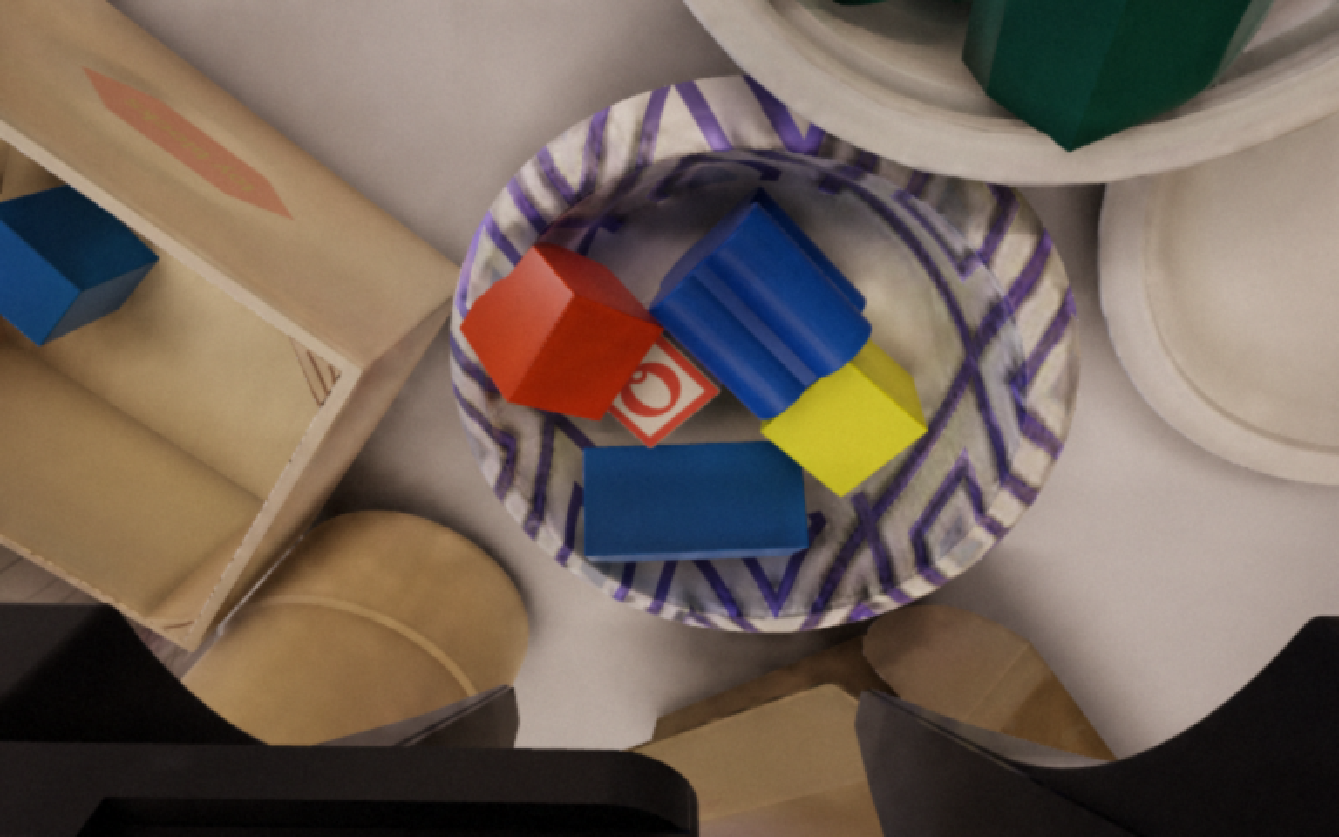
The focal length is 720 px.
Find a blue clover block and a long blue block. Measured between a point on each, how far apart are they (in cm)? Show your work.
Blue clover block: at (747, 276), depth ~ 15.7 cm
Long blue block: at (652, 499), depth ~ 19.0 cm
Difference in the image plane ~ 5.6 cm
Depth difference = 19.0 - 15.7 = 3.3 cm
Straight-line distance = sqrt(difference in the image plane**2 + depth difference**2) = sqrt(5.6**2 + 3.3**2) = 6.5 cm
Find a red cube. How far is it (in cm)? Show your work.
Position in the image: (560, 353)
Edges: (504, 277), (616, 397)
Size in the image = sqrt((616 - 504)**2 + (397 - 277)**2) = 164 px
Real size ~ 3.8 cm
Distance from the camera = focal length * real size / size in the image = 720 * 3.8 / 164 = 16.7 cm
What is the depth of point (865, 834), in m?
0.23
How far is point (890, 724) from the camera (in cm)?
13.0
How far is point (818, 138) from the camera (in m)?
0.14
